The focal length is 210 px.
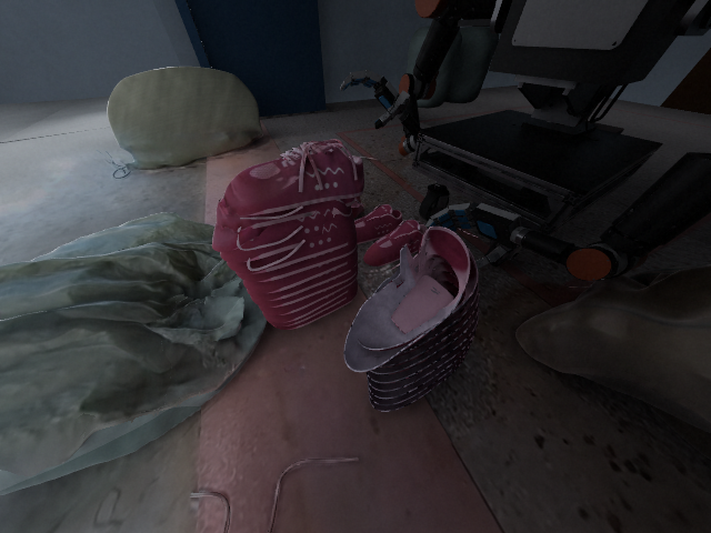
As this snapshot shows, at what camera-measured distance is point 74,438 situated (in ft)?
1.06

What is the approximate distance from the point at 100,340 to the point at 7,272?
11.68 inches

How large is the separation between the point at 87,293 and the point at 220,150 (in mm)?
1413

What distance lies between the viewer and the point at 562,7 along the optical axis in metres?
0.47

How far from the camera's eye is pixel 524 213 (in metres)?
0.58

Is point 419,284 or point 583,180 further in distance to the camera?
point 583,180

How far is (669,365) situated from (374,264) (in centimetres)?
64.6

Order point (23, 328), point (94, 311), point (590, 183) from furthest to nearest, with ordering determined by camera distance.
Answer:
point (590, 183), point (94, 311), point (23, 328)

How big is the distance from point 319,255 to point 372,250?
1.170 ft

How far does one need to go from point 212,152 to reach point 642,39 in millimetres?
1915

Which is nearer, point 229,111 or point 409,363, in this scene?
point 409,363

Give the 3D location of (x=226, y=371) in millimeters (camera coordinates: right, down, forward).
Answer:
(-298, 241, 488)

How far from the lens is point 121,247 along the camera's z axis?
0.65m

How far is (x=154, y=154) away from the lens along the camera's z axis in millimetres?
1369

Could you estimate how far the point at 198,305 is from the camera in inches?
21.16

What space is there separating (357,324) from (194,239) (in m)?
0.73

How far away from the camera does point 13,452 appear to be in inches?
11.33

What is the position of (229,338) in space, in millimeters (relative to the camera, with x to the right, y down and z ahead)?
(-308, 175, 518)

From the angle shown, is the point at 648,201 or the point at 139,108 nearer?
the point at 648,201

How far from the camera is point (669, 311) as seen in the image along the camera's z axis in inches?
16.32

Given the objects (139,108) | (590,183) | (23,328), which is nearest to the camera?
(23,328)

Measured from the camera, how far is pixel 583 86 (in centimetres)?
52.3

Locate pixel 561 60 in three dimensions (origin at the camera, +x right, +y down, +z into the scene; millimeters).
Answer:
(486, -486, 500)
